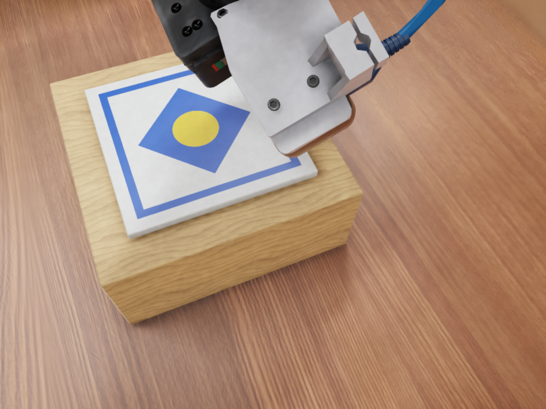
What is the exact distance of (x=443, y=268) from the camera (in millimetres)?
355

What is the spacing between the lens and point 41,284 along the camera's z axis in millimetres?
341

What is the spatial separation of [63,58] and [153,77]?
0.170 m

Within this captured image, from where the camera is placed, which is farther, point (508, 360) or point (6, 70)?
point (6, 70)

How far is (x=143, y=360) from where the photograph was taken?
316mm

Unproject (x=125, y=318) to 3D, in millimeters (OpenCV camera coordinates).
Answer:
(-96, 74, 316)

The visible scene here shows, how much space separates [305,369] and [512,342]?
14.2 cm

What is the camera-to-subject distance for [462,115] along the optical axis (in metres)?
0.431

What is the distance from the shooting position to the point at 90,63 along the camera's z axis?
452 millimetres

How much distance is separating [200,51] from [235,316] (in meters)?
0.179

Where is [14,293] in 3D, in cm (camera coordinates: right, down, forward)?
(-17.9, 6.2, 33.7)

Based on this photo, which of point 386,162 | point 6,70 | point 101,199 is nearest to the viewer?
point 101,199

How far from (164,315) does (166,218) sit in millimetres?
86

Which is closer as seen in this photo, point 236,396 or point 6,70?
point 236,396

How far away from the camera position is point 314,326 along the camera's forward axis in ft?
1.084

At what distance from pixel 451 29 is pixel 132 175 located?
36.5 cm

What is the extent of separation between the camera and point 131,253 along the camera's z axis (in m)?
0.275

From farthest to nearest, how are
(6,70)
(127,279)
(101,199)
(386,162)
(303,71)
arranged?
(6,70) → (386,162) → (101,199) → (127,279) → (303,71)

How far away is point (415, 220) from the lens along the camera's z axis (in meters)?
0.375

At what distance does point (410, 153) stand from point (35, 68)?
0.345m

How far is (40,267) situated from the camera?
0.348 m

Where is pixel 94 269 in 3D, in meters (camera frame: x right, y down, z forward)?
(-0.128, 0.046, 0.348)

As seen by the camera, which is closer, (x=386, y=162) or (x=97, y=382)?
(x=97, y=382)
